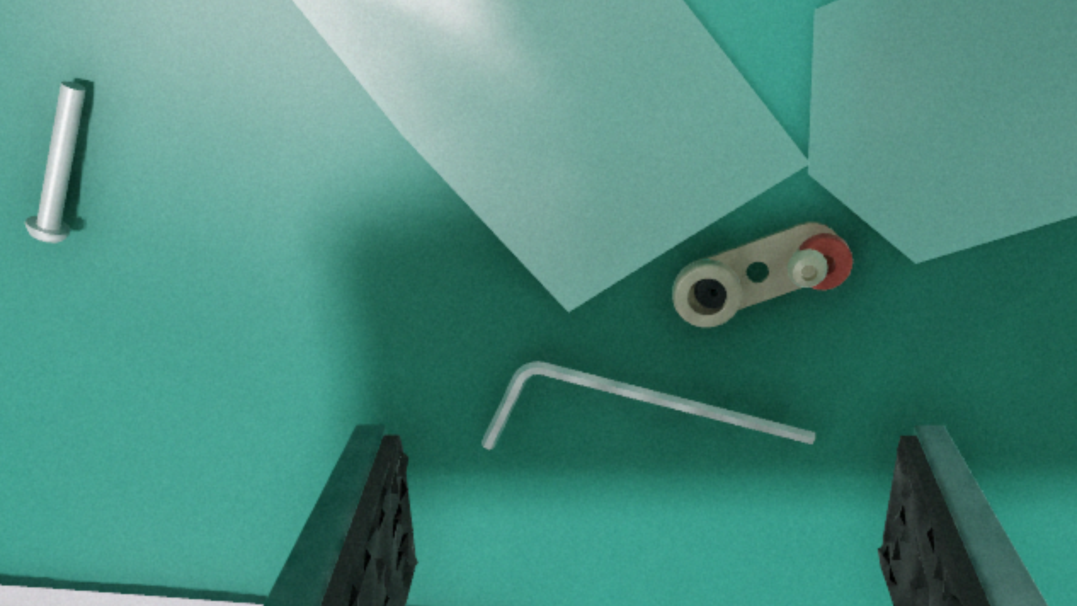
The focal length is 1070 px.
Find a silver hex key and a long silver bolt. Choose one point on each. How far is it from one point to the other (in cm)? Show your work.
Silver hex key: at (547, 368), depth ≈ 16.1 cm
Long silver bolt: at (65, 140), depth ≈ 14.1 cm
Offset in the image plane ≈ 6.8 cm
Depth offset = 16.1 - 14.1 = 2.0 cm
Total distance = sqrt(offset in the image plane^2 + depth offset^2) = sqrt(6.8^2 + 2.0^2) = 7.1 cm
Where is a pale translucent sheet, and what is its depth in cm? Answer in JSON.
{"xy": [674, 137], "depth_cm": 14.3}
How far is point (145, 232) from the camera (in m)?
0.152
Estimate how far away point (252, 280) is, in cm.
15.6
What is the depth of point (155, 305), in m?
0.158
